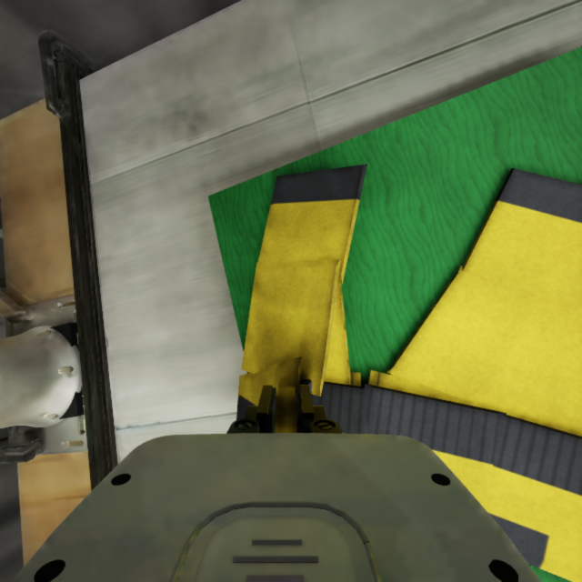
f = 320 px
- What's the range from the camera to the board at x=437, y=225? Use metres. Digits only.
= 0.225
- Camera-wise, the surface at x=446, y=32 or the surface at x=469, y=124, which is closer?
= surface at x=469, y=124
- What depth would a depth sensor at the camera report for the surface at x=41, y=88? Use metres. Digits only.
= 0.489
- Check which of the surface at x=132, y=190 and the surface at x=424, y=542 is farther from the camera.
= surface at x=132, y=190
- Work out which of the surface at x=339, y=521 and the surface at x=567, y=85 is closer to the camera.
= surface at x=339, y=521
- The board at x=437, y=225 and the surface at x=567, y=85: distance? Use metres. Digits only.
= 0.122
